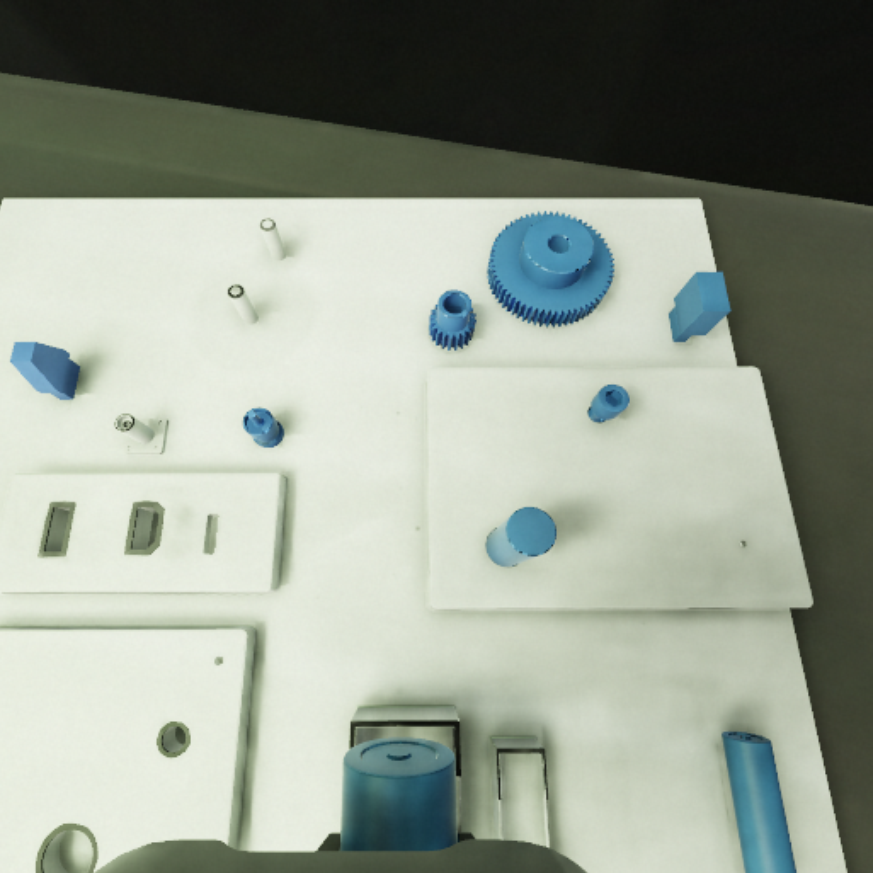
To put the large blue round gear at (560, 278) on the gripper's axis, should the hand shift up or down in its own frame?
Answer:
up
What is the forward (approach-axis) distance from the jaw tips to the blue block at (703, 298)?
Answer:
approximately 72 mm
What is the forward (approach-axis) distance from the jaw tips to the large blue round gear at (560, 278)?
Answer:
approximately 84 mm
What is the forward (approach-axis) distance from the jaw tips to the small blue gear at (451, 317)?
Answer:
approximately 74 mm
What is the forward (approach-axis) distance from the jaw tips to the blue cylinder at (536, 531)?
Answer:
approximately 18 mm
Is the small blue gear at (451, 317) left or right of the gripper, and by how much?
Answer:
right by 23 mm
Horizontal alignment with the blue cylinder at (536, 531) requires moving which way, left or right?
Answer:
right
